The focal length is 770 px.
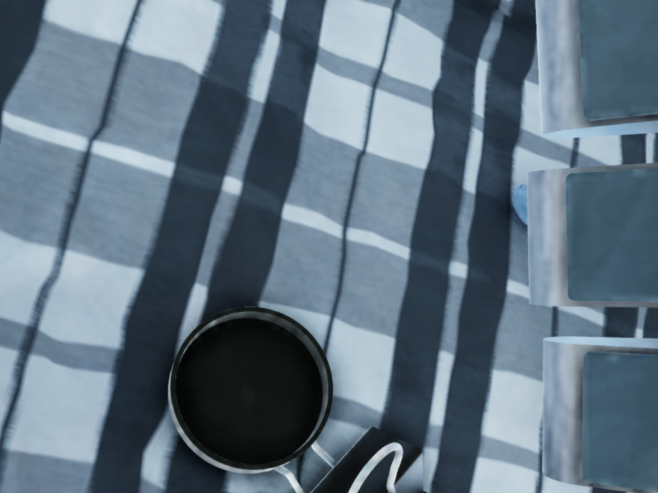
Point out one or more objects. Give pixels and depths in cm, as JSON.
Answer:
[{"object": "black cap", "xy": [264, 373], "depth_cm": 15.8}]

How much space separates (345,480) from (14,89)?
10.3 centimetres

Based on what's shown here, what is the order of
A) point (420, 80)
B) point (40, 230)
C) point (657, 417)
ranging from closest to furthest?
point (657, 417), point (40, 230), point (420, 80)

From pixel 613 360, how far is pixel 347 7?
0.11m

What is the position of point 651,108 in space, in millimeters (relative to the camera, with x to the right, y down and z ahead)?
(52, -22, 123)

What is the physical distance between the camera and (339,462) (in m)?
0.16

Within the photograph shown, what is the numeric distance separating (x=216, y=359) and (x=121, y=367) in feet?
0.06

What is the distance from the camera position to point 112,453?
14.5 cm

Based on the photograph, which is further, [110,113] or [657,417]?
[110,113]

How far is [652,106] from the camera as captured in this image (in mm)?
123

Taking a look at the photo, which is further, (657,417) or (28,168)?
(28,168)

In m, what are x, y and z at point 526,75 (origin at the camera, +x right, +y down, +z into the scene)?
(0.055, -0.048, 0.216)

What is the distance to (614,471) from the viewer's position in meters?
0.13

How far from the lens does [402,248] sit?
7.30 inches

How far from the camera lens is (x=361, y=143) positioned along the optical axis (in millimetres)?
187

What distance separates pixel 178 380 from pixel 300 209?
0.05 m

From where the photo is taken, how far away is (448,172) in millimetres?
194

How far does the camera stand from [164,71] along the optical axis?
0.536 ft
